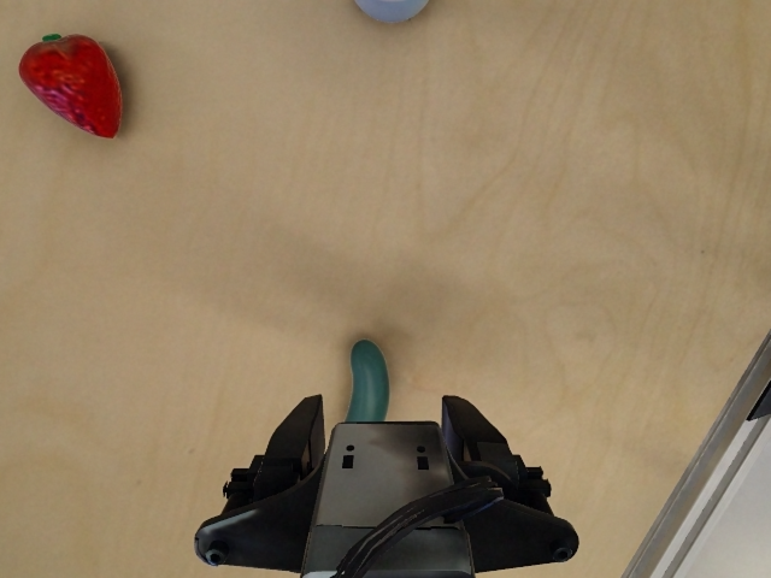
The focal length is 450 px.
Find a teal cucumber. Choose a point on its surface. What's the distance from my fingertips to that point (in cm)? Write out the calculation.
Where the fingertips would meet: pixel (386, 420), depth ≈ 18.5 cm
Teal cucumber: pixel (370, 385), depth ≈ 24.8 cm
Forward = object depth - fingertip depth = 24.8 - 18.5 = 6.3 cm
Right of the fingertips ≈ -0.9 cm
Down from the fingertips ≈ -0.1 cm
Straight-line distance = √(forward² + right² + down²) = √(6.3² + (-0.9)² + (-0.1)²) = 6.4 cm
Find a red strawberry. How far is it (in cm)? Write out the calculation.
Location: (94, 98)
Opposite edges: (51, 111), (107, 56)
Apparent size = √((107 - 51)² + (111 - 56)²) = 78 px
Real size ≈ 3.9 cm
Distance = focal length × real size / apparent size = 450 × 3.9 / 78 = 22.5 cm
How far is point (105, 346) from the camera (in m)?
0.271
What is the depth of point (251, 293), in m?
0.266
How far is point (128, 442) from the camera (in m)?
0.280
